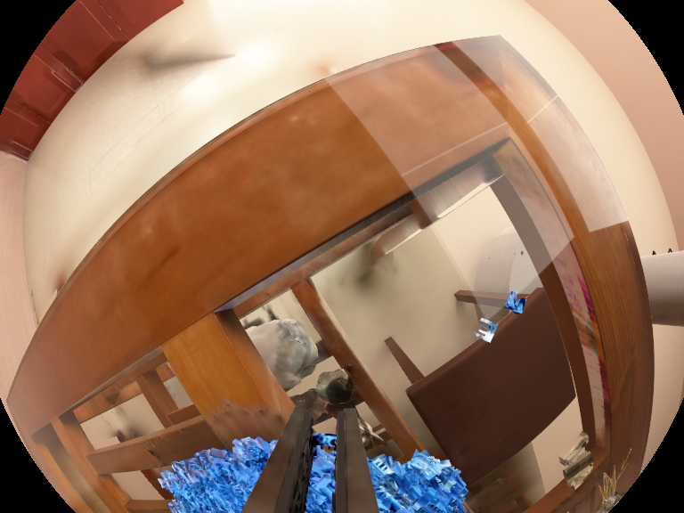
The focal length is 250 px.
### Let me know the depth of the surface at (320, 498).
It's roughly 87 mm from the lens.

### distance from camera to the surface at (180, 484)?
Close to 92 mm.

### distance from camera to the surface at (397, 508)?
The surface at (397, 508) sits about 81 mm away.

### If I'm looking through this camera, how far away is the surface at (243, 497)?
Maybe 89 mm.

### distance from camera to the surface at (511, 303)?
Close to 106 mm.

